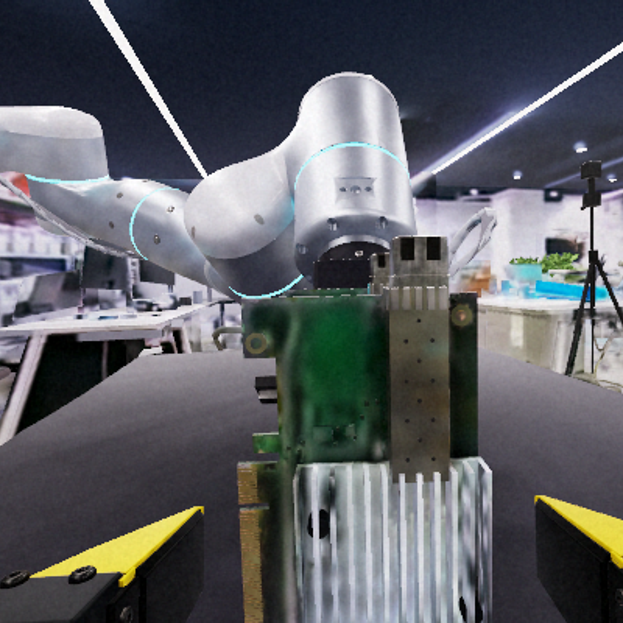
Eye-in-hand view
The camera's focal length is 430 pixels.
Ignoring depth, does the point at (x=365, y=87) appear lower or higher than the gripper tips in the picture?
Higher
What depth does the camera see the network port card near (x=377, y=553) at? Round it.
12 cm
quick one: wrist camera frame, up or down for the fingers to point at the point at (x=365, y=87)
Up
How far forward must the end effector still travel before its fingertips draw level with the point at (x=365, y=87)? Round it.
26 cm
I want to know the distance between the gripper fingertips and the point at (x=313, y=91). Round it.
39 cm
